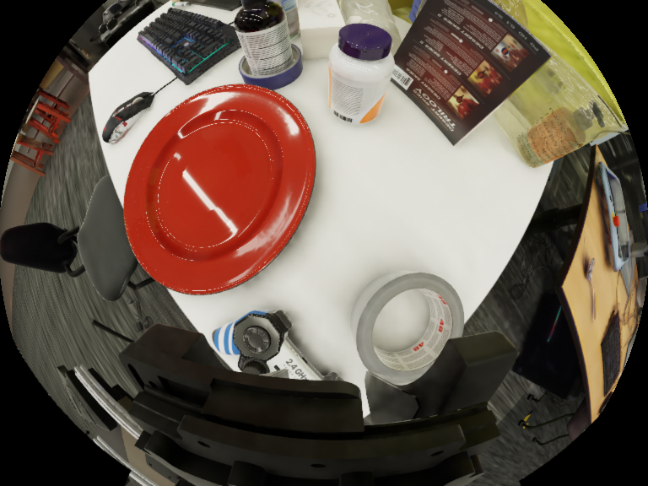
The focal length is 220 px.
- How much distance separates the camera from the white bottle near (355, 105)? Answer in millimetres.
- approximately 197 mm
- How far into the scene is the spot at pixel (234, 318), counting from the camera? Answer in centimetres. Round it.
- approximately 22 cm
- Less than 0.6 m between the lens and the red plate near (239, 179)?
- yes
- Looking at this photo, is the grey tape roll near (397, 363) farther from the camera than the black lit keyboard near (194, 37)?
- no
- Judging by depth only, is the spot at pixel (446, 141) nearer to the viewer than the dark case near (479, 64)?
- no
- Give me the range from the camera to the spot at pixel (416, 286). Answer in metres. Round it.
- approximately 0.17 m
